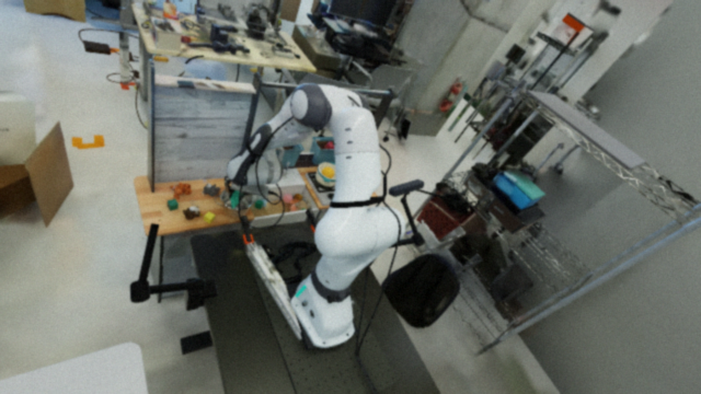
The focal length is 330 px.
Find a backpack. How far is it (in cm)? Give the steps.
Pixel: (426, 303)
Endpoints: (397, 312), (448, 261)
Size in the image = √((448 - 397)² + (312 - 261)²) = 72 px
Actual size ≈ 44.6 cm
Distance from the camera = focal length · actual size / size in the image = 330 · 44.6 / 72 = 204.4 cm
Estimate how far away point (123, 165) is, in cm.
200.2
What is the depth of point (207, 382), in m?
1.417
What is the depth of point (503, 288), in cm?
226.0
